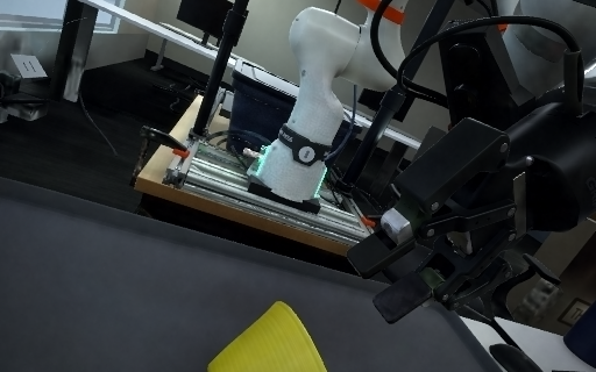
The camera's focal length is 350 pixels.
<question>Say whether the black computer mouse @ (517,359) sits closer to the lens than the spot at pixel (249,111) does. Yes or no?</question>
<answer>Yes</answer>
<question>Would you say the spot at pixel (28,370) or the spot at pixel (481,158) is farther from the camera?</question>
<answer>spot at pixel (28,370)</answer>
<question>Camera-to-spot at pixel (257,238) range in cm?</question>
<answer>80.6</answer>
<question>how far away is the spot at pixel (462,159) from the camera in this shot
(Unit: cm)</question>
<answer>18.4</answer>
